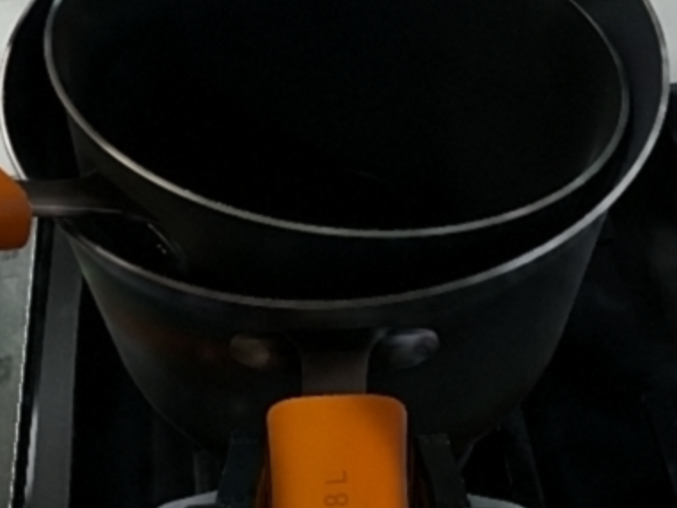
### Work out how far point [226, 187] is from the camera's viewpoint.
Estimated at 40.7 centimeters.

### Give the range difference of point [448, 389] relative to point [397, 336].
Just about 3.7 centimeters.

### Please tell me the depth of point [651, 315] as seen from the camera.
About 46.9 centimeters from the camera.

